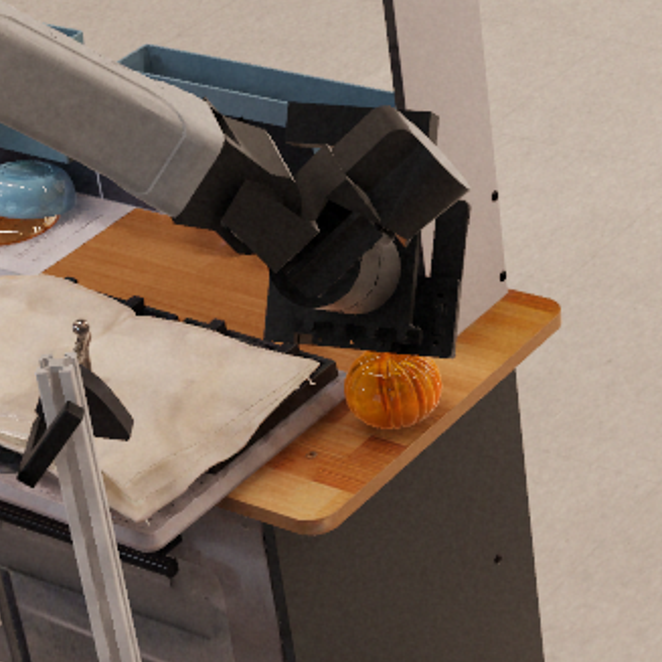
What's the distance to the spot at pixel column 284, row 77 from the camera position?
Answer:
1.77m
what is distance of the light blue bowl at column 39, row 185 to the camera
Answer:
1.92m
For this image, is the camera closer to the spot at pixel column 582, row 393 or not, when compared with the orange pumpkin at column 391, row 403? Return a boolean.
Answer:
false
